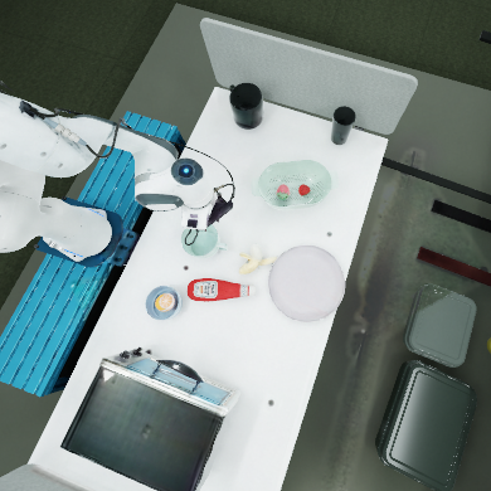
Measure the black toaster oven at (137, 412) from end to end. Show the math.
Actual span ≈ 38.6 cm
Endpoints: (87, 390), (218, 448)
Apparent span = √((218 − 87)² + (448 − 390)²) = 143 px
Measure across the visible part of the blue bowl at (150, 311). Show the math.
Actual span ≈ 12.9 cm
Endpoints: (144, 302), (182, 302)
Apparent span = 182 − 144 = 38 px
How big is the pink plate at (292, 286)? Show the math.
Actual span ≈ 27.1 cm
Endpoints: (279, 256), (334, 310)
Apparent span = √((334 − 279)² + (310 − 256)²) = 77 px
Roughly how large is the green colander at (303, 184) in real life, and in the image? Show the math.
Actual span ≈ 30.8 cm
Endpoints: (252, 189), (338, 181)
Apparent span = √((338 − 252)² + (189 − 181)²) = 86 px
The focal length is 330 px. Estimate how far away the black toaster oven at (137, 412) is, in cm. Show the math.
Depth = focal length × actual span ÷ apparent span = 330 × 38.6 ÷ 143 = 89.1 cm
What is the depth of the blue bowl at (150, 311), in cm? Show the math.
Depth = focal length × actual span ÷ apparent span = 330 × 12.9 ÷ 38 = 112.0 cm
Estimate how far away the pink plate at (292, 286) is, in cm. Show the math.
Depth = focal length × actual span ÷ apparent span = 330 × 27.1 ÷ 77 = 116.1 cm
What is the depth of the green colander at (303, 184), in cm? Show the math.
Depth = focal length × actual span ÷ apparent span = 330 × 30.8 ÷ 86 = 118.2 cm
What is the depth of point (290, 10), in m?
2.277
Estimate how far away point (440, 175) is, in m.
1.939
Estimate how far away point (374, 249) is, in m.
1.813
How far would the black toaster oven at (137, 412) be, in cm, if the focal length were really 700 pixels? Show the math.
Depth = focal length × actual span ÷ apparent span = 700 × 38.6 ÷ 143 = 189.0 cm
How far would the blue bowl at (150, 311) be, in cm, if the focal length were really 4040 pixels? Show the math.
Depth = focal length × actual span ÷ apparent span = 4040 × 12.9 ÷ 38 = 1371.5 cm
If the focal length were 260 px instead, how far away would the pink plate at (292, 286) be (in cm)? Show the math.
Depth = focal length × actual span ÷ apparent span = 260 × 27.1 ÷ 77 = 91.5 cm
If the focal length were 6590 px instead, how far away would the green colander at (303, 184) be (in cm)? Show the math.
Depth = focal length × actual span ÷ apparent span = 6590 × 30.8 ÷ 86 = 2360.1 cm
